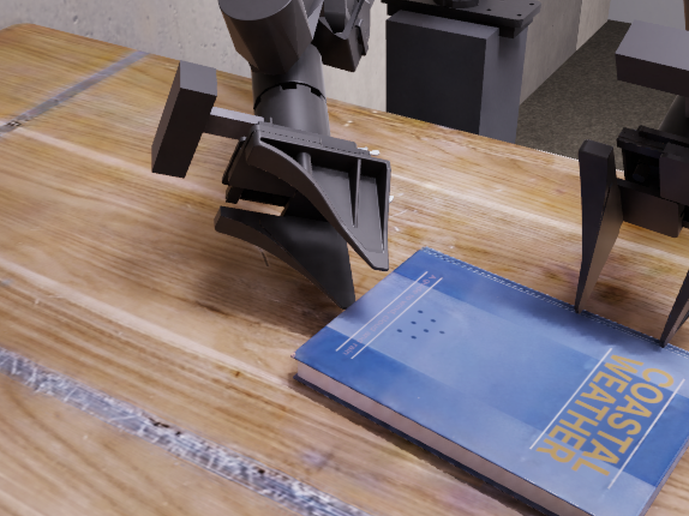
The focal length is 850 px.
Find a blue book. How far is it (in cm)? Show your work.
Pixel: (549, 371)
Edges: (363, 294), (678, 463)
Apparent size = √((678 − 363)² + (463 − 294)²) = 357 px
Real size ≈ 24.4 cm
Distance from the camera = focal length × real size ÷ apparent size = 850 × 24.4 ÷ 357 = 58.1 cm
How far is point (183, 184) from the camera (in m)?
0.800
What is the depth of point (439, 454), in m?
0.537
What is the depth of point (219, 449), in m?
0.551
